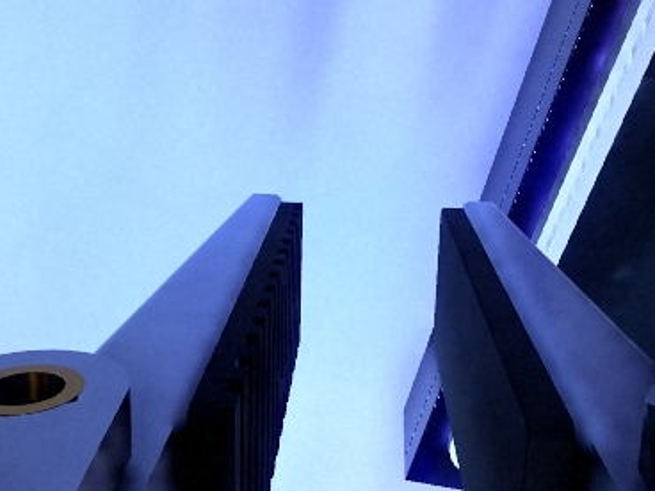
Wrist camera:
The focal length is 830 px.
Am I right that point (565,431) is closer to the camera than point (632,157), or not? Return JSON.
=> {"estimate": true}
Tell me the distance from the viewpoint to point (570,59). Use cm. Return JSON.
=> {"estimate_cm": 14.1}
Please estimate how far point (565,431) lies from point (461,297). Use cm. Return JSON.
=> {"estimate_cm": 3.5}
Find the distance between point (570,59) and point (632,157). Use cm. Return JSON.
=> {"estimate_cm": 2.9}
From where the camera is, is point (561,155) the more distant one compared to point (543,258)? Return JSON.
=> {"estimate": true}
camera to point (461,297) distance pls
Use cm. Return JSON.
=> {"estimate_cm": 8.8}
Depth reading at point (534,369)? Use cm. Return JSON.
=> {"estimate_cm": 6.1}
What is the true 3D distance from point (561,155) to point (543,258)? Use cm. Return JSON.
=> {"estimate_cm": 7.1}
